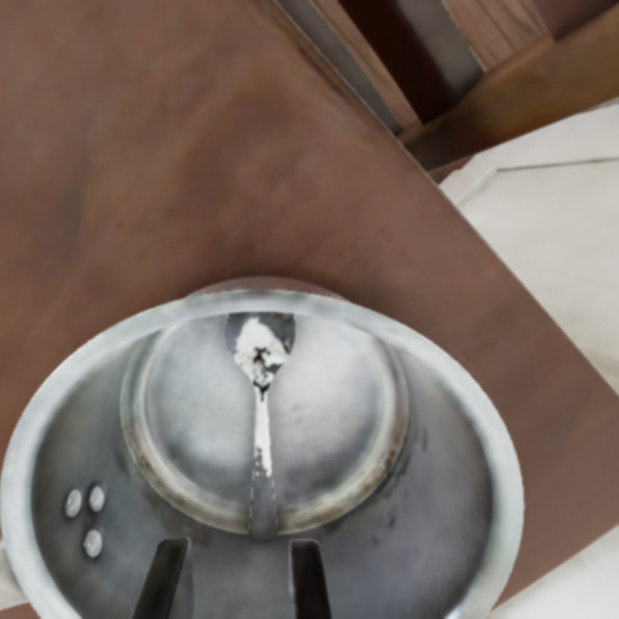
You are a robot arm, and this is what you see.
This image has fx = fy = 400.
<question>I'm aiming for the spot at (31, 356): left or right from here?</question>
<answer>left</answer>
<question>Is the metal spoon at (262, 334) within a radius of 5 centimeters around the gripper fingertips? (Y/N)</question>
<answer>N</answer>
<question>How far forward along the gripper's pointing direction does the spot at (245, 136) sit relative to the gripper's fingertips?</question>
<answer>approx. 9.9 centimeters</answer>
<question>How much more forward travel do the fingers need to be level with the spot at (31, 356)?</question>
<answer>approx. 10.6 centimeters</answer>
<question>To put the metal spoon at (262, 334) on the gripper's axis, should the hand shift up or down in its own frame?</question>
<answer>up</answer>
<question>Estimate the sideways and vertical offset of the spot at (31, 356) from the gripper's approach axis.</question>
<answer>left: 10.7 centimeters, up: 1.6 centimeters</answer>
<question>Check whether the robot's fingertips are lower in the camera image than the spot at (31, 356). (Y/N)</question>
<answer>Y</answer>
